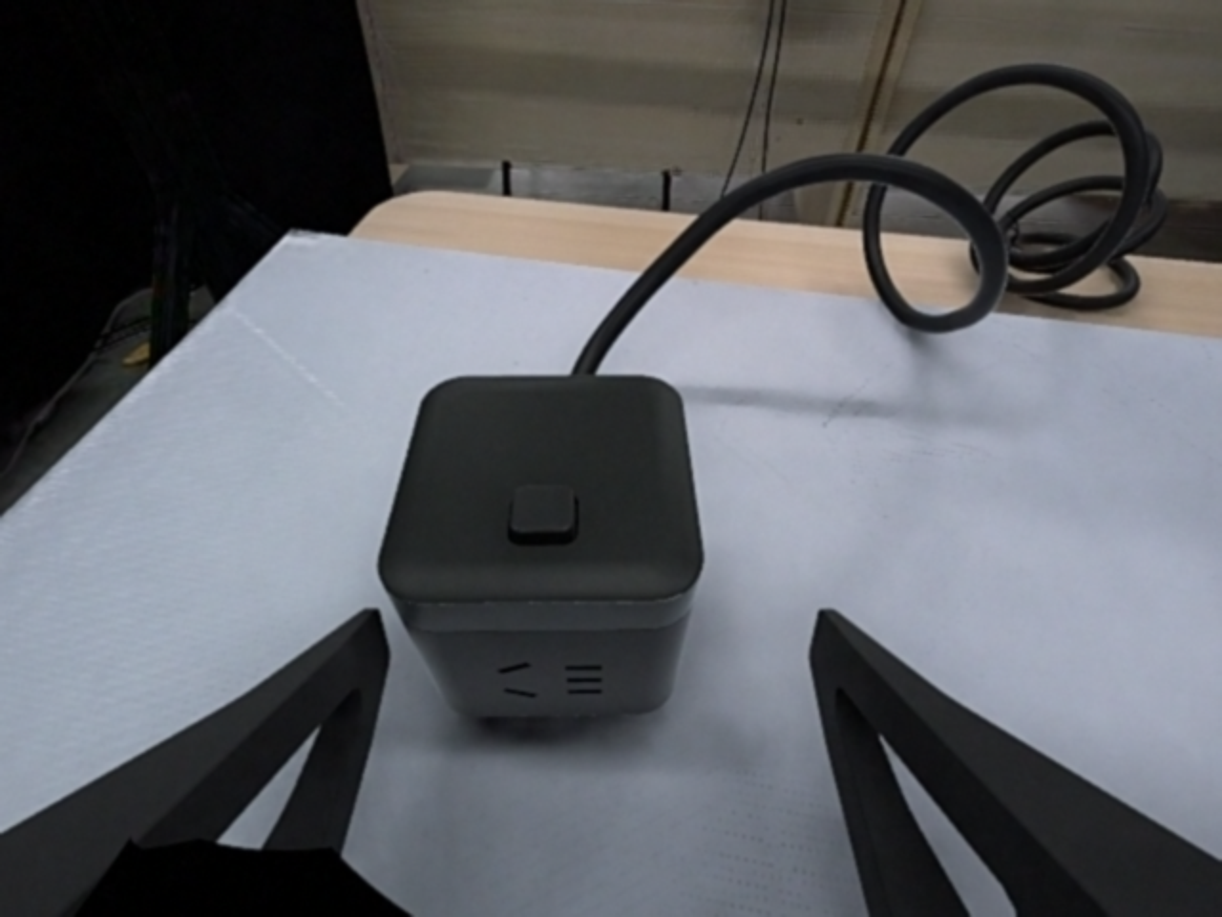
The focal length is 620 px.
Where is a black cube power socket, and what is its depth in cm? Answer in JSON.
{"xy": [487, 522], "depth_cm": 11.8}
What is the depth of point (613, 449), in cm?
13.1
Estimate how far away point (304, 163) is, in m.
1.15
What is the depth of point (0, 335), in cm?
104.1
